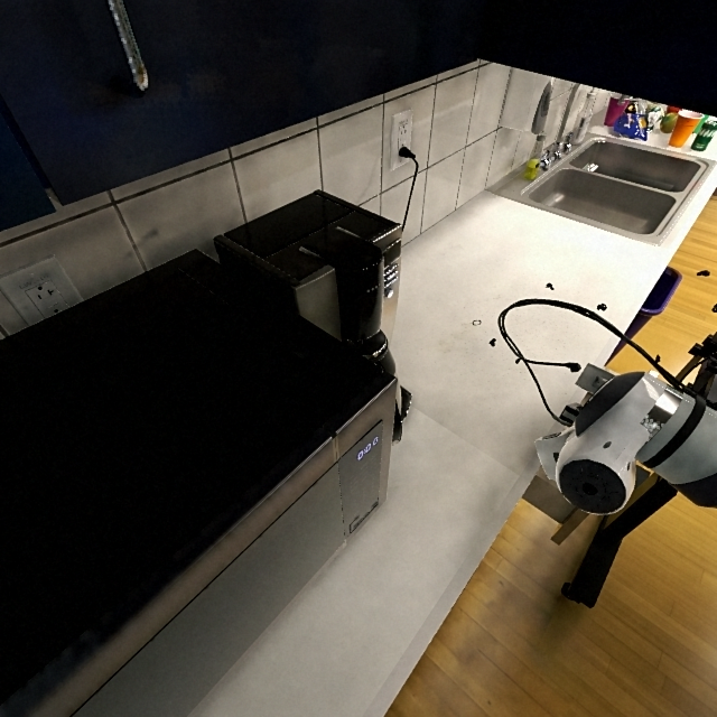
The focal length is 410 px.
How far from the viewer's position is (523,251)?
3.993 ft

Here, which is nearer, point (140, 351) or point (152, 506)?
point (152, 506)

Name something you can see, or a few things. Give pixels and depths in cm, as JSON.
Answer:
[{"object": "socket", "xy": [398, 161], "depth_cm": 101.3}, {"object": "blue chip bag", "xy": [632, 123], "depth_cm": 181.1}]

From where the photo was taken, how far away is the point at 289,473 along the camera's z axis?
37.4cm

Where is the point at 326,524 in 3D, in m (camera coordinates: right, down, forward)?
(-0.039, 0.204, 0.505)

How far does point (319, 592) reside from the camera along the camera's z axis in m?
0.604

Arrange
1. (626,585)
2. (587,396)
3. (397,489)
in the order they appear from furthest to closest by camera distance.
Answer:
(626,585) → (587,396) → (397,489)

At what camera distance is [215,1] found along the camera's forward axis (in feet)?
0.746

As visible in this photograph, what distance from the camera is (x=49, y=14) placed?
18.1 centimetres

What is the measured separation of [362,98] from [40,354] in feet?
1.476

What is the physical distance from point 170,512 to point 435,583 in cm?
42.9

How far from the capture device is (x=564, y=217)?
1.351 metres

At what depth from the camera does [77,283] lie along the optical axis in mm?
591

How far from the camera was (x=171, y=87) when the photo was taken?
0.759 ft

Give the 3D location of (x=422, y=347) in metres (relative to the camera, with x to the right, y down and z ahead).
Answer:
(0.148, -0.024, 0.947)

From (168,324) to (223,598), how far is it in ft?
1.037

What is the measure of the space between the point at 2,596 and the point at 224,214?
59.7 cm

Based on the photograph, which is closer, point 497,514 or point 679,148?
point 497,514
